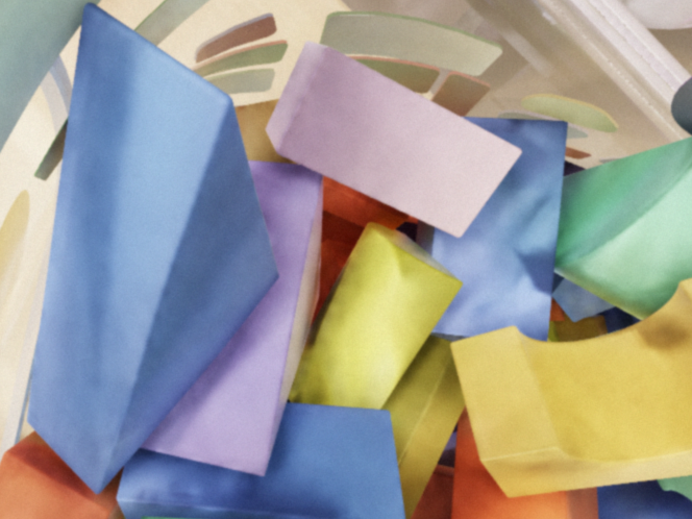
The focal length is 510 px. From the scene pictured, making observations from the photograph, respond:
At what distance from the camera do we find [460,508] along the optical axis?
6.84 inches

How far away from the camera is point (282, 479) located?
13.0cm

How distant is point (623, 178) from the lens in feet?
0.58

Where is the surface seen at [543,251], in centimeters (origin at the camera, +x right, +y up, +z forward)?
(5.9, 0.1, 18.3)

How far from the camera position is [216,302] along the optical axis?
11.1 centimetres

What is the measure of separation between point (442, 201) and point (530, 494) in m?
0.09

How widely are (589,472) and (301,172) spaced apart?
11.5cm

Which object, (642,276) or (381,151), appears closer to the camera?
(381,151)

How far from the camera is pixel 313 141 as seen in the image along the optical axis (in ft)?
0.46

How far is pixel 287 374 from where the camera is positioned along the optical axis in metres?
0.14

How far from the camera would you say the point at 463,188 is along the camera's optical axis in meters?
0.16

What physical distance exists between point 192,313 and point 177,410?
0.04 meters

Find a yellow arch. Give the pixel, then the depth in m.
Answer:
[656, 403], 0.153 m

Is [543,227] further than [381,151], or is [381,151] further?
[543,227]

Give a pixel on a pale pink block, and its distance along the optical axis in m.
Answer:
(445,169), 0.153 m

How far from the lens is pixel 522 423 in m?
0.14

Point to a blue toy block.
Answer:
(193,256)

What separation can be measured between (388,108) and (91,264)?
0.09 m

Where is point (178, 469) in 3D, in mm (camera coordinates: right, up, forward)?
(-46, -57, 126)
